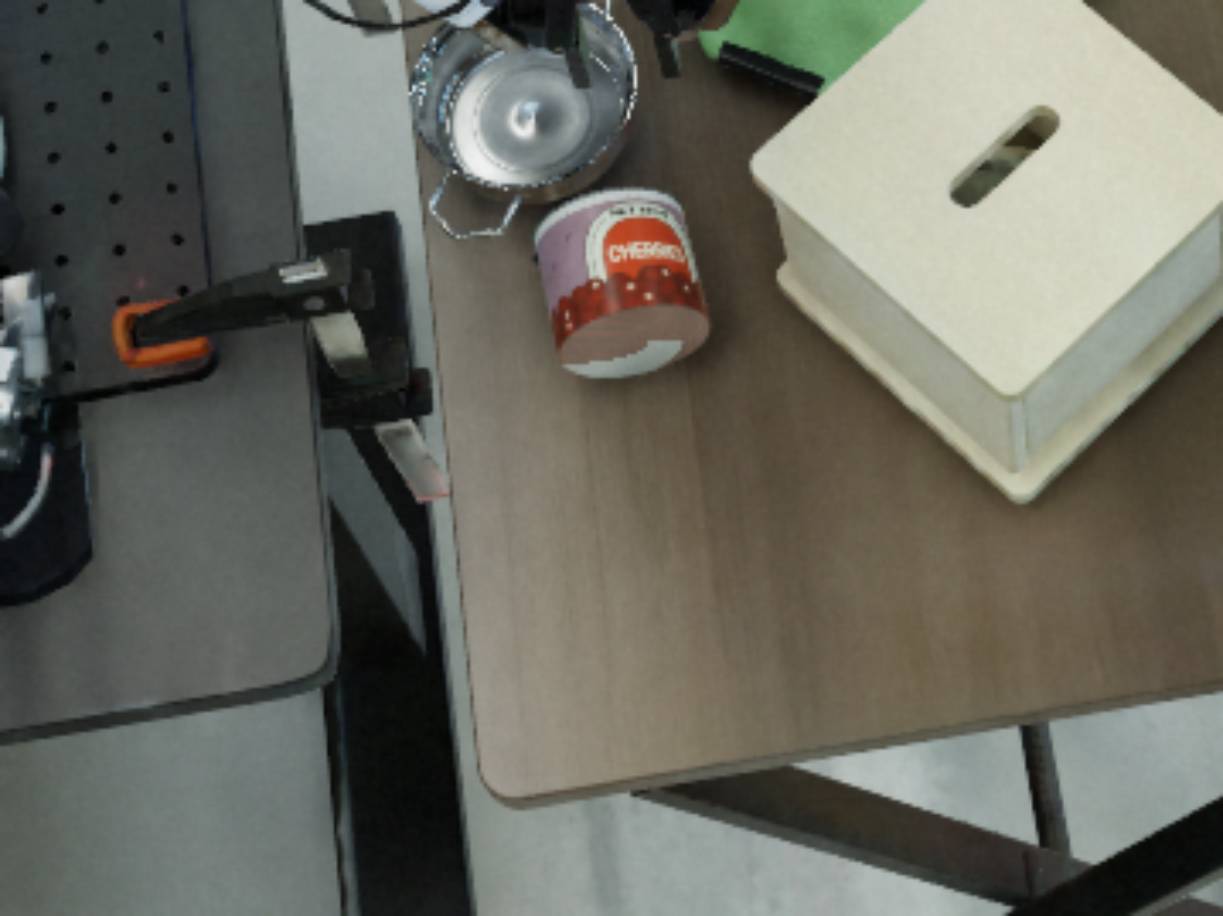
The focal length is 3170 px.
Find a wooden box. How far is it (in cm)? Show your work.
Pixel: (1027, 62)
Opposite edges: (862, 61), (1168, 367)
Span in pixels = sqrt((1168 - 862)^2 + (367 - 61)^2) = 433 px
Physical span ≈ 18.5 cm
Depth = focal length * physical span / span in pixels = 3170 * 18.5 / 433 = 135.4 cm
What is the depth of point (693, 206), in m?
1.387
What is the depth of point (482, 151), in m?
1.405
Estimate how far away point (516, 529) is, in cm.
132.9
